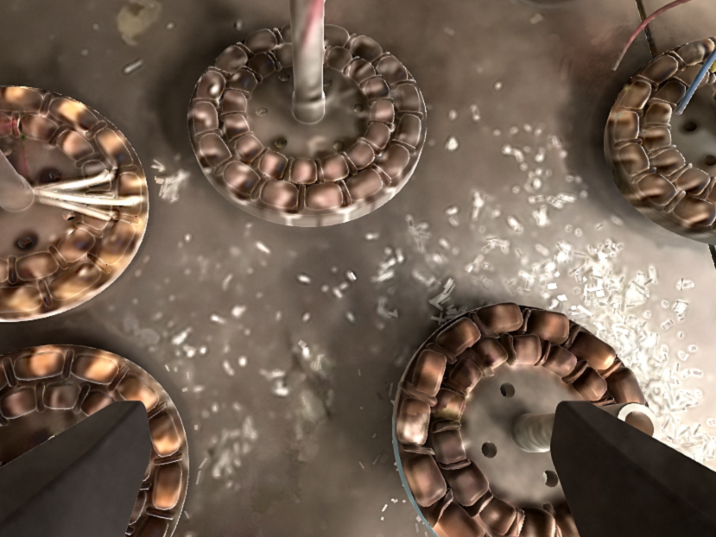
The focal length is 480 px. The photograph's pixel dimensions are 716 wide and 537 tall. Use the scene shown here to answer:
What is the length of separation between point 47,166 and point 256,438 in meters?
0.202

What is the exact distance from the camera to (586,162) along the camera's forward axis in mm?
315

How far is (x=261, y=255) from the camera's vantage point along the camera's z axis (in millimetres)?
303

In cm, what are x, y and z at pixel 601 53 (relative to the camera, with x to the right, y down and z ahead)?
(16.4, -14.5, 32.3)

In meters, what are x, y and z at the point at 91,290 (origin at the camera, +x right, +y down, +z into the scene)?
(-0.150, 0.012, 0.266)

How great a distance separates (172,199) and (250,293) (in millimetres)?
80

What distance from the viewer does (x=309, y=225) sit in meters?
0.259

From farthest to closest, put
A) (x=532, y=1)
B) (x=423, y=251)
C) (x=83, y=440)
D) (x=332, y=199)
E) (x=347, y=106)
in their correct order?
(x=532, y=1)
(x=423, y=251)
(x=347, y=106)
(x=332, y=199)
(x=83, y=440)

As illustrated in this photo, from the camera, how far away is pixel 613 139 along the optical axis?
294 mm

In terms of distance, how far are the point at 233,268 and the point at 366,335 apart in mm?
94

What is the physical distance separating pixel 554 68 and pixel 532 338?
18.5 centimetres

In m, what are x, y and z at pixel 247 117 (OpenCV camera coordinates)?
(-0.063, -0.086, 0.269)

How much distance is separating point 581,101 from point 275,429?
0.289 meters

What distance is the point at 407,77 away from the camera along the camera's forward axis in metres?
0.288

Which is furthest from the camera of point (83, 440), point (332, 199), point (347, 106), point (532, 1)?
point (532, 1)

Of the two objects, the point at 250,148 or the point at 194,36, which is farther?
the point at 194,36

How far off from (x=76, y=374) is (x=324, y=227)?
163 millimetres

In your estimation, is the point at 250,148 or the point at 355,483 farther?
the point at 355,483

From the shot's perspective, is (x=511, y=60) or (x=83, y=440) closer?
(x=83, y=440)

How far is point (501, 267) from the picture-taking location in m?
0.306

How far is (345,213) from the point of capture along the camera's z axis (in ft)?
0.832

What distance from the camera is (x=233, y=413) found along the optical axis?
0.960 ft

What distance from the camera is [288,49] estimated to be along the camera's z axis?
0.281m
